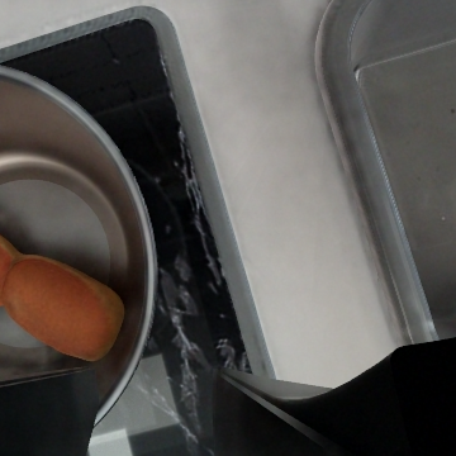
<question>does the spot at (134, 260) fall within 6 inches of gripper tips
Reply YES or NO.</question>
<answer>YES</answer>
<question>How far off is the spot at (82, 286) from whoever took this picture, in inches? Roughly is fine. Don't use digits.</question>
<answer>six inches</answer>
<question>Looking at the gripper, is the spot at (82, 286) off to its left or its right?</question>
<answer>left</answer>
